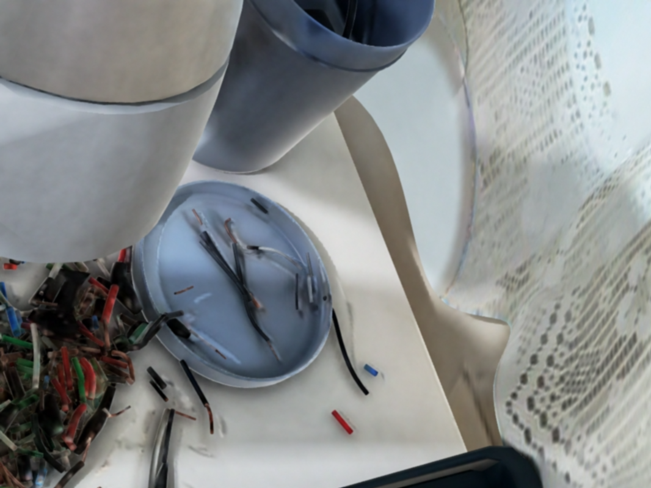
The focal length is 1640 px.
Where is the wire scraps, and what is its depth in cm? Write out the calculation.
Pixel: (134, 305)
Edges: (117, 261), (138, 314)
Span in pixels = √((138 - 117)² + (314 - 261)²) = 57 px
Physical span ≈ 3.5 cm
Distance = focal length · physical span / span in pixels = 1640 · 3.5 / 57 = 100.7 cm
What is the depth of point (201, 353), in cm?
99.1
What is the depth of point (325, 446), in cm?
101.9
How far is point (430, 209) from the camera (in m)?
1.14
